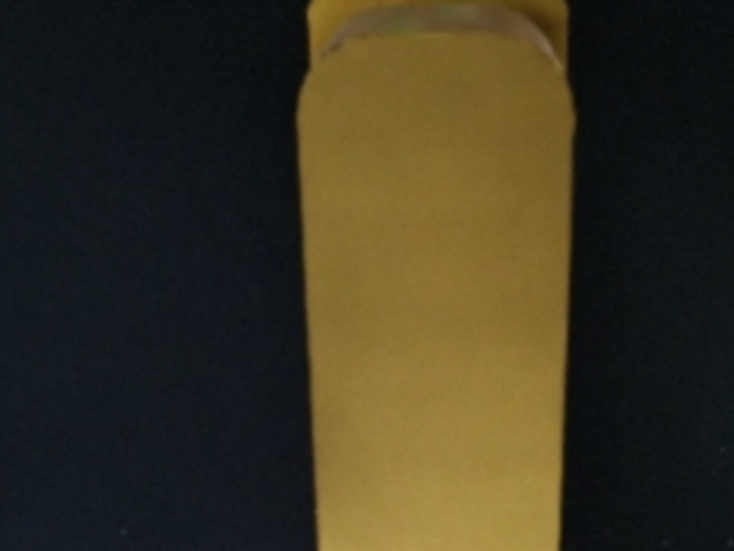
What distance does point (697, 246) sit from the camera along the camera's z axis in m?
0.15

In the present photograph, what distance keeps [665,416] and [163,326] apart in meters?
0.08

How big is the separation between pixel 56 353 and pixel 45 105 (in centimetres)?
3.9

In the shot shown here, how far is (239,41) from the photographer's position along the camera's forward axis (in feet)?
0.48

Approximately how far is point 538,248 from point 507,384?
1.7 cm

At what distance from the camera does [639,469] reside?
0.17 metres

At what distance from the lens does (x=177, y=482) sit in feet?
0.57

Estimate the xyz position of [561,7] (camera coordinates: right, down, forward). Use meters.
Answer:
(0.023, -0.032, 0.122)

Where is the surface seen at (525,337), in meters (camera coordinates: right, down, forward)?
(0.018, 0.007, 0.116)

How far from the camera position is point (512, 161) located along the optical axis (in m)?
0.11

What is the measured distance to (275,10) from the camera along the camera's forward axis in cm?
14.3

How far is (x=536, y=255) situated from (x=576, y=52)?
0.04 meters

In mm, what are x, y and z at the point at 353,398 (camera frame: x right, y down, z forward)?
(-1, 14, 121)

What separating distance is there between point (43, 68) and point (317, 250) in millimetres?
59

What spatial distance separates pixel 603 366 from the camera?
161mm

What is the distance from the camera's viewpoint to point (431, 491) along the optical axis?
0.12 metres

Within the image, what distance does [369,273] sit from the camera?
0.12 meters
